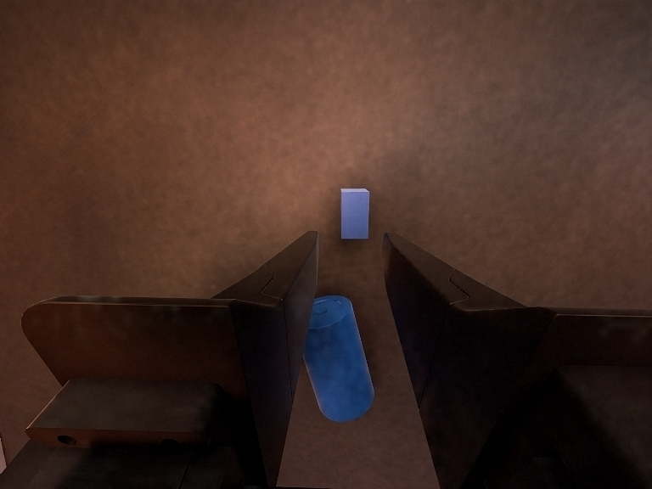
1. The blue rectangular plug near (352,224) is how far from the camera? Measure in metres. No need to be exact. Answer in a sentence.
The z-distance from the camera to the blue rectangular plug near (352,224) is 0.13 metres.
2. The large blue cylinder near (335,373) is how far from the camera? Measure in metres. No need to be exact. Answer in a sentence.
The z-distance from the camera to the large blue cylinder near (335,373) is 0.14 metres.
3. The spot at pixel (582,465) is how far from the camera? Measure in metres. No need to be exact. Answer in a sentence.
The z-distance from the camera to the spot at pixel (582,465) is 0.03 metres.
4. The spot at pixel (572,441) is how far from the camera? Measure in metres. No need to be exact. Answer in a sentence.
The z-distance from the camera to the spot at pixel (572,441) is 0.04 metres.
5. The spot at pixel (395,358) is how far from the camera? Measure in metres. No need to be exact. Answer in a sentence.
The z-distance from the camera to the spot at pixel (395,358) is 0.18 metres.
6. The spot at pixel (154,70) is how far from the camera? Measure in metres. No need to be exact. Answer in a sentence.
The z-distance from the camera to the spot at pixel (154,70) is 0.14 metres.
